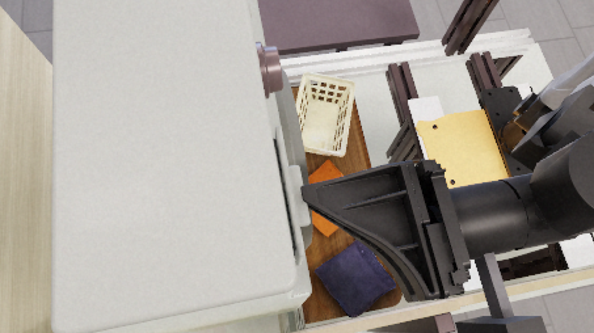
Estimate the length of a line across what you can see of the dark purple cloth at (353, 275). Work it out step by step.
Physical span ~ 9.7 cm
Edge pixels: (337, 254), (373, 303)
Span in pixels = sqrt((373 - 337)**2 + (303 - 254)**2) = 61 px
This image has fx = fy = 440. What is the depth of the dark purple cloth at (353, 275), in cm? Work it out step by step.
Depth = focal length * physical span / span in pixels = 440 * 9.7 / 61 = 70.0 cm
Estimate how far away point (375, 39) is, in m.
1.086
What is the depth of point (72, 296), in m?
0.255
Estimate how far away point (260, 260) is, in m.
0.271
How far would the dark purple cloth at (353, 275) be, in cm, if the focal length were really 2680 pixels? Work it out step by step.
Depth = focal length * physical span / span in pixels = 2680 * 9.7 / 61 = 426.2 cm
